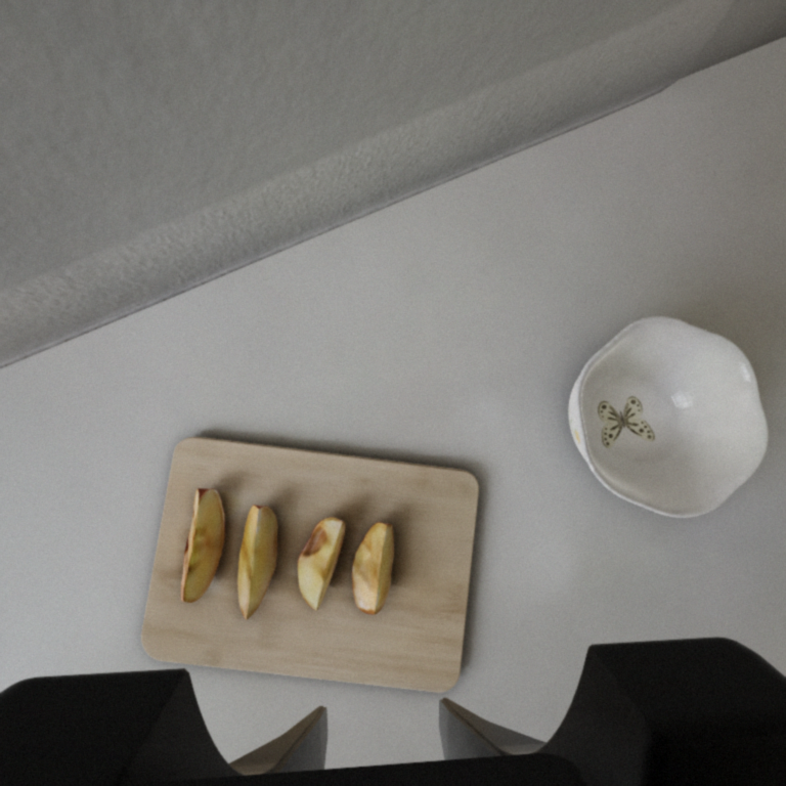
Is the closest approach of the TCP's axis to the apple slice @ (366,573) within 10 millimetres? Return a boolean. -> False
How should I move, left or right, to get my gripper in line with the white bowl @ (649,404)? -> right
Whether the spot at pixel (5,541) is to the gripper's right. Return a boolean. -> False
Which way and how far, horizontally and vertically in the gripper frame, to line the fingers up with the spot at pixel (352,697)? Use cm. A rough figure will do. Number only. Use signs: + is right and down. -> (-2, 13)
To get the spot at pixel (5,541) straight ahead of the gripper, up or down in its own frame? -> down
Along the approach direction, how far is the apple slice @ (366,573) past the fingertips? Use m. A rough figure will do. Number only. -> 0.12
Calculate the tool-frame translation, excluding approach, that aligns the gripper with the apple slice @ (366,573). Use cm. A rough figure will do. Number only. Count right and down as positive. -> (-1, 3)
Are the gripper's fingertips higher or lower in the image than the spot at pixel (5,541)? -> Lower
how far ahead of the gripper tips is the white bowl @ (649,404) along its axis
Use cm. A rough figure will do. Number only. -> 16
